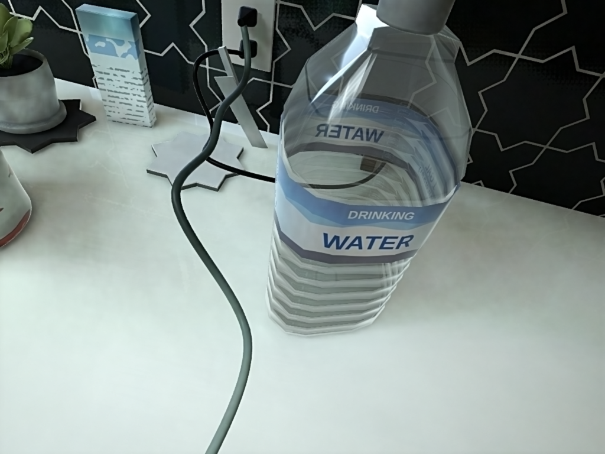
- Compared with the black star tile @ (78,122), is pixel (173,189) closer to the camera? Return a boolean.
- True
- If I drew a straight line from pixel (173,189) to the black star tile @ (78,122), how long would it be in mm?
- ~318 millimetres
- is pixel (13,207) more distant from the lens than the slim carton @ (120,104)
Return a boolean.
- False
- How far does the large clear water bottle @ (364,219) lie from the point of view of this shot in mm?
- ~230 millimetres
